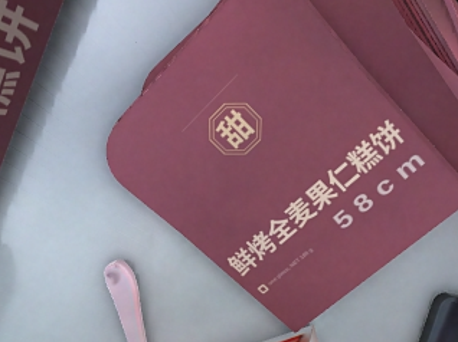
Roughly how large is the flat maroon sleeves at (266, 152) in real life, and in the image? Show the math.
Actual span ≈ 19.8 cm
Endpoints: (178, 50), (371, 274)
Span in the image = √((371 − 178)² + (274 − 50)²) = 296 px
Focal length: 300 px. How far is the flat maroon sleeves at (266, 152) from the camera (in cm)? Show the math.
Distance from the camera = focal length × actual span ÷ span in the image = 300 × 19.8 ÷ 296 = 20.1 cm
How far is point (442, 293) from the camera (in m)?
0.237
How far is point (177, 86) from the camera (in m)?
0.179
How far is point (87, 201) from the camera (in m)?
0.204
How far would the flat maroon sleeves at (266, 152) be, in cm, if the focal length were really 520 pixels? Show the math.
Distance from the camera = focal length × actual span ÷ span in the image = 520 × 19.8 ÷ 296 = 34.8 cm
